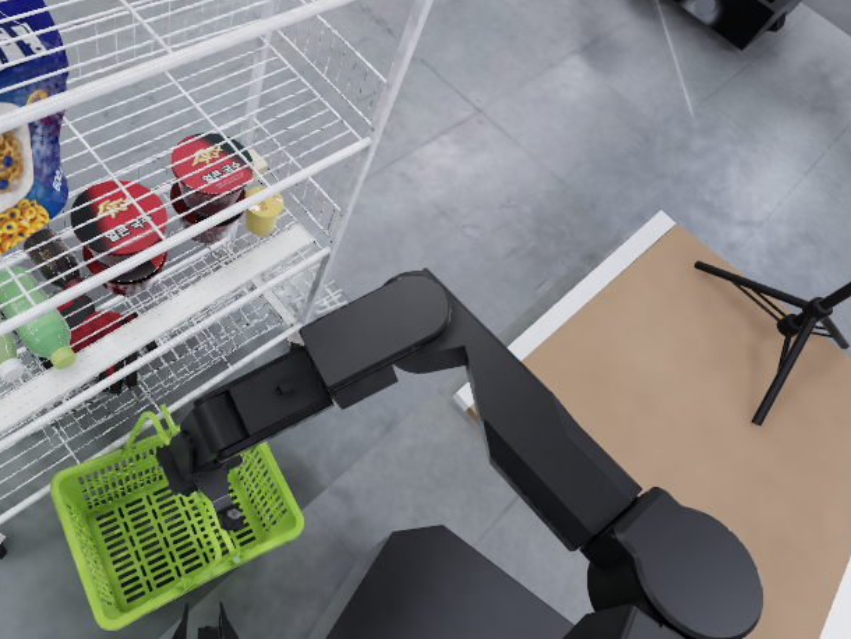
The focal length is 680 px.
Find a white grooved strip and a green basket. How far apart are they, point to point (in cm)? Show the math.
White grooved strip: at (176, 309), depth ~ 105.8 cm
Green basket: at (69, 504), depth ~ 111.0 cm
Difference in the image plane ~ 36.7 cm
Depth difference = 111.0 - 105.8 = 5.2 cm
Distance = sqrt(difference in the image plane**2 + depth difference**2) = sqrt(36.7**2 + 5.2**2) = 37.1 cm
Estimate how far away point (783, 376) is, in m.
1.624
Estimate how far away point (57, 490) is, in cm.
107.5
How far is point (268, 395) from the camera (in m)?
0.782
